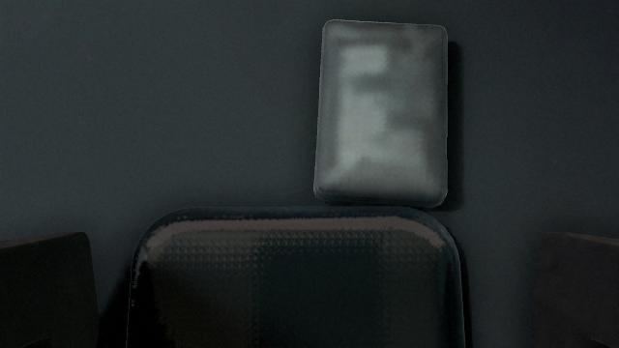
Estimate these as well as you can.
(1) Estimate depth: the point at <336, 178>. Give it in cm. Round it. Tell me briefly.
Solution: The camera is separated from the point at <336, 178> by 9 centimetres.
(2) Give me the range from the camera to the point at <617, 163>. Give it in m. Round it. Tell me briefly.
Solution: The point at <617, 163> has a depth from the camera of 0.10 metres.
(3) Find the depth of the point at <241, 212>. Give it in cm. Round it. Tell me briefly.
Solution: From the viewpoint of this photo, the point at <241, 212> is 9 centimetres away.
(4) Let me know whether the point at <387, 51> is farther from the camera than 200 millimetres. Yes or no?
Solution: no
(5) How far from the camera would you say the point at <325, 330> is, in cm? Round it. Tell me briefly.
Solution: From the lens, the point at <325, 330> is about 9 centimetres away.
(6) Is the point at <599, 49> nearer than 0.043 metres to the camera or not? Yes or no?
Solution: no
